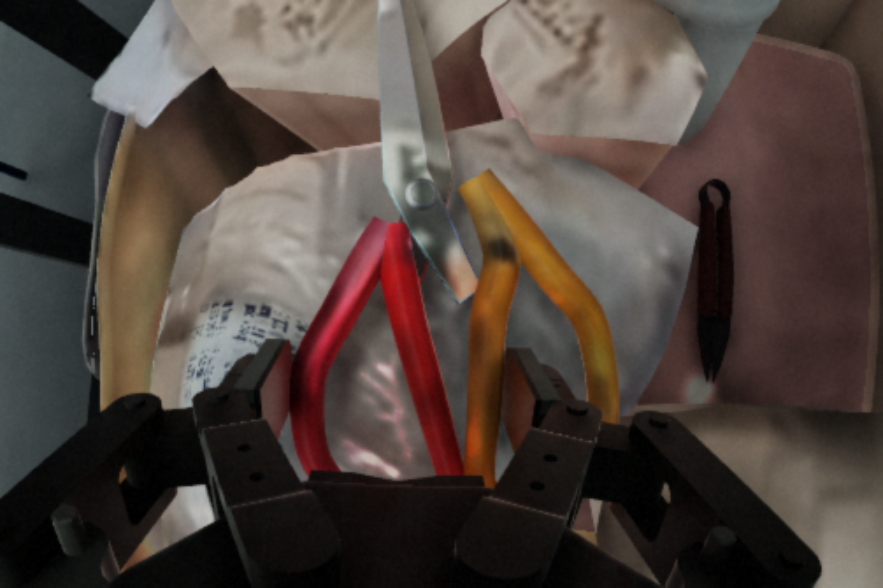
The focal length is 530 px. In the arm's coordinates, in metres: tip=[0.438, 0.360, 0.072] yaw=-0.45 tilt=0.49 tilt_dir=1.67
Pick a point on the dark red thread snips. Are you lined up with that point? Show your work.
Dark red thread snips: pixel (722, 290)
Going straight down, the gripper lands at: (422, 375)
Error right in the picture ~ 0.136 m
Error up in the picture ~ 0.042 m
Picture right, in the arm's axes = (cos(yaw), sin(yaw)) = (cos(-0.45), sin(-0.45)) = (0.900, -0.435)
Picture up, in the arm's axes = (-sin(yaw), cos(yaw)) = (0.435, 0.900)
Move = error right * picture right + error up * picture up = 0.136 * (0.900, -0.435) + 0.042 * (0.435, 0.900) = (0.141, -0.021) m
Target = tip + move = (0.438, 0.360) + (0.141, -0.021) = (0.579, 0.339) m
Length of the move = sqrt(0.141**2 + (-0.021)**2) = 0.143 m
Lined up (within 0.02 m)? 0.143 >= 0.02, so no
